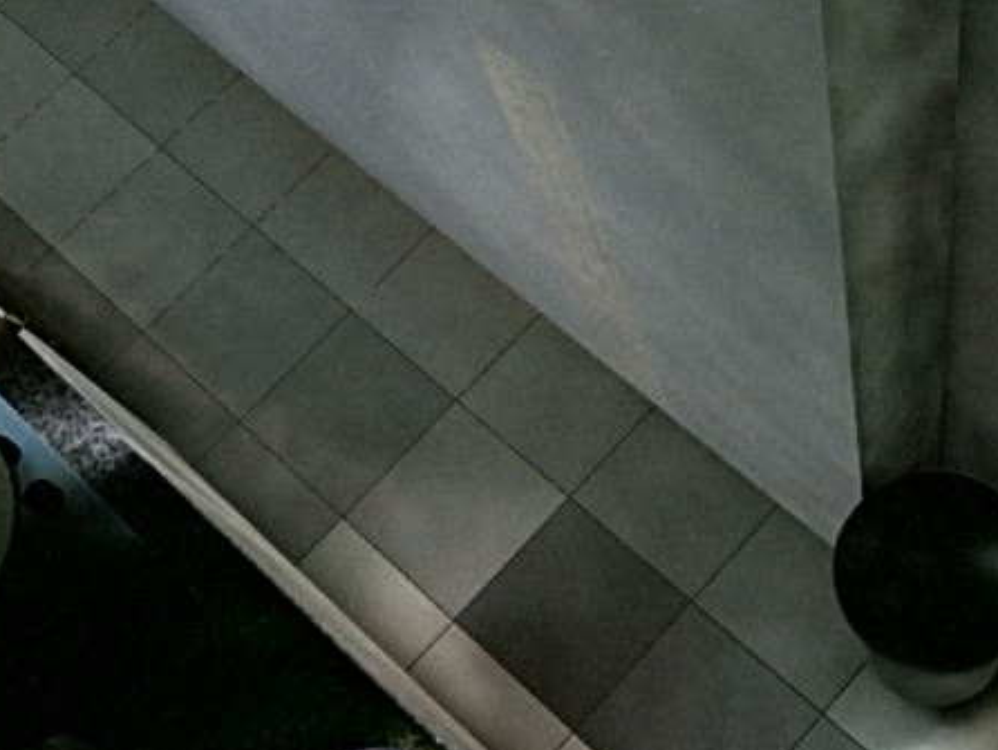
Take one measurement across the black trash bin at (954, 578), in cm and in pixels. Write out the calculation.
Real size ≈ 29.3 cm
Edges: (937, 472), (937, 673)
Apparent size = 673 - 472 = 201 px
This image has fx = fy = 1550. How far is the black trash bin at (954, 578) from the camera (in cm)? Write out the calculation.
Distance from the camera = focal length × real size / apparent size = 1550 × 29.3 / 201 = 225.9 cm
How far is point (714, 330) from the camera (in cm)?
217.5
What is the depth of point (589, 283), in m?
2.496
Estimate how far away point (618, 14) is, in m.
1.534
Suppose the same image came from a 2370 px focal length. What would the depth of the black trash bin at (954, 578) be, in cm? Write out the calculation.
Distance from the camera = focal length × real size / apparent size = 2370 × 29.3 / 201 = 345.5 cm
